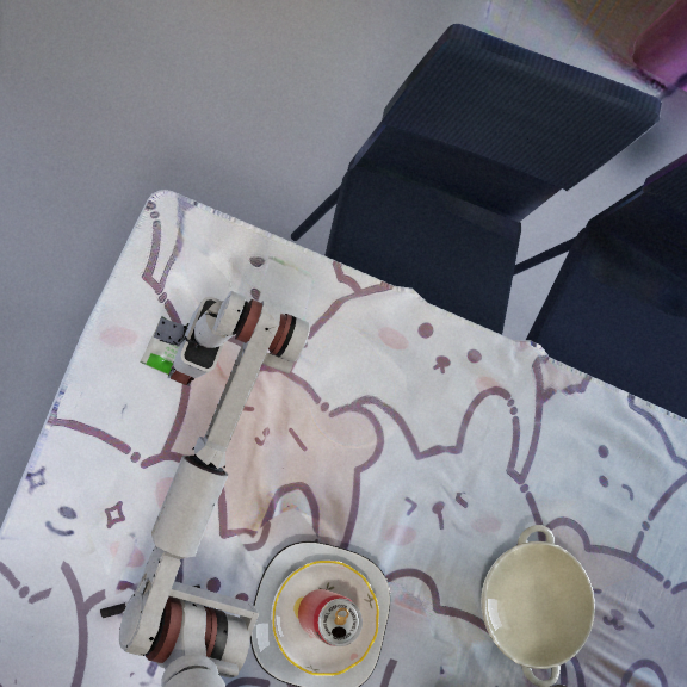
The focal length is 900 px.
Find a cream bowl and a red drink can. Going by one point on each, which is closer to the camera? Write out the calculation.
Cream bowl: pixel (531, 582), depth ≈ 132.0 cm
Red drink can: pixel (317, 613), depth ≈ 115.1 cm
Comparison: 115.1 < 132.0
Closer to the camera: red drink can
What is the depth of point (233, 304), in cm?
92.3
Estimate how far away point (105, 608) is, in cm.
118.2
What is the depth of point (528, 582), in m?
1.320
